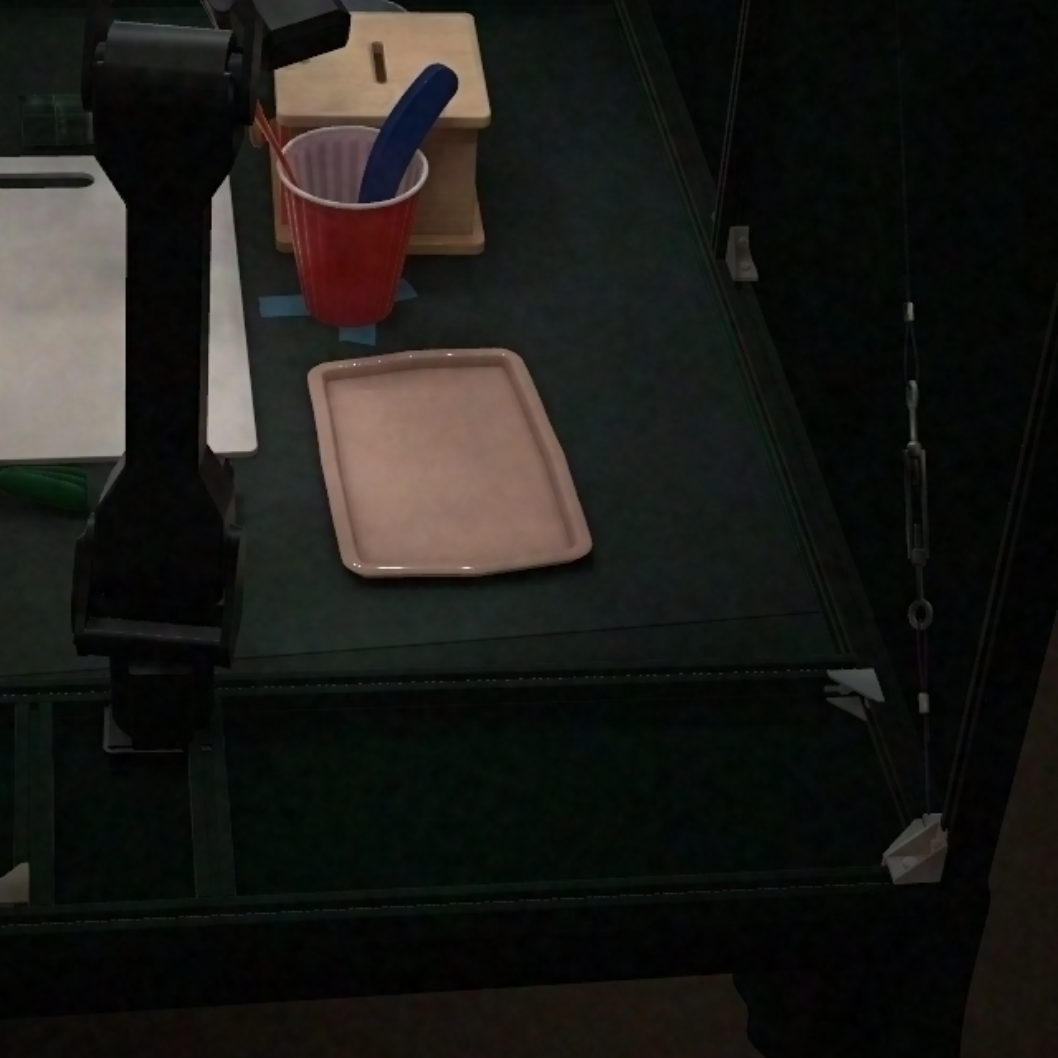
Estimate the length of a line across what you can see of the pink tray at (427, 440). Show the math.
Physical size ≈ 15.5 cm
Opposite edges: (325, 481), (560, 445)
Size in the image = sqrt((560 - 325)^2 + (481 - 445)^2) = 238 px
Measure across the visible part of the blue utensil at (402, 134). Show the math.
Physical size ≈ 2.8 cm
Opposite edges: (383, 123), (419, 144)
Size in the image = sqrt((419 - 383)^2 + (144 - 123)^2) = 42 px
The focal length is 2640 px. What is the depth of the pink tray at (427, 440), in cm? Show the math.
Distance from the camera = focal length * physical size / size in the image = 2640 * 15.5 / 238 = 171.9 cm
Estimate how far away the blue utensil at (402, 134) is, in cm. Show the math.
Distance from the camera = focal length * physical size / size in the image = 2640 * 2.8 / 42 = 176.0 cm
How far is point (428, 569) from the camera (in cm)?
159.0
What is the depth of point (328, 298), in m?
1.785
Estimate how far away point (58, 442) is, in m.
1.674
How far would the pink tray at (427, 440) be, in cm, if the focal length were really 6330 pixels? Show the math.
Distance from the camera = focal length * physical size / size in the image = 6330 * 15.5 / 238 = 412.2 cm
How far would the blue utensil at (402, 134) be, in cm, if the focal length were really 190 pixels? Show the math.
Distance from the camera = focal length * physical size / size in the image = 190 * 2.8 / 42 = 12.7 cm
